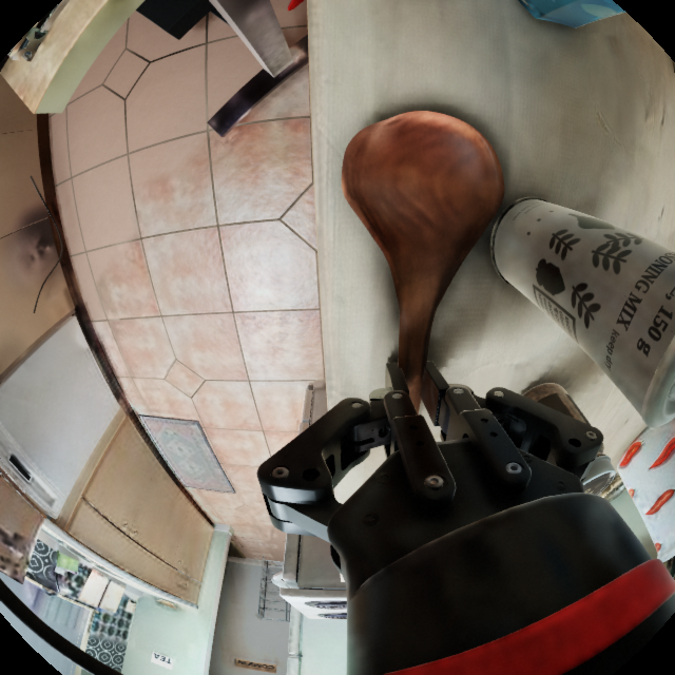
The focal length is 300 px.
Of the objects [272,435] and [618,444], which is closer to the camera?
[618,444]

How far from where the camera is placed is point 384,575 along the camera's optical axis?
1.74 inches

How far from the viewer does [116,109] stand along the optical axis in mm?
701

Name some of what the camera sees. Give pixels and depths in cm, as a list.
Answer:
- brown wooden spoon [425,215]: 12.4 cm
- white shaker bottle [604,315]: 6.3 cm

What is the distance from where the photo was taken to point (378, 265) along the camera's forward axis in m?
0.14

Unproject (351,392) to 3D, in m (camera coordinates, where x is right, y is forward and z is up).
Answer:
(0.009, 0.186, -0.035)

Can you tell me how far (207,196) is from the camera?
935mm

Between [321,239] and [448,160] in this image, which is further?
[321,239]

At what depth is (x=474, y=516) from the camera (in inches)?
2.58

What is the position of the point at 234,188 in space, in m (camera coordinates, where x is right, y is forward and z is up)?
(-0.362, 0.925, 0.526)

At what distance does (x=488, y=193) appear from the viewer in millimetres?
110

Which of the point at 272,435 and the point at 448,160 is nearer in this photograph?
the point at 448,160

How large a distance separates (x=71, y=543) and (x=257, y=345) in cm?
138.2

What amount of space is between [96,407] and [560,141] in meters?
1.78

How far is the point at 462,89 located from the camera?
0.10m

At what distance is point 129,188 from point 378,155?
126.2 cm

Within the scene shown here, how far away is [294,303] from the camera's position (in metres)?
1.16

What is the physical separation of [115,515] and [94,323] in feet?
3.49
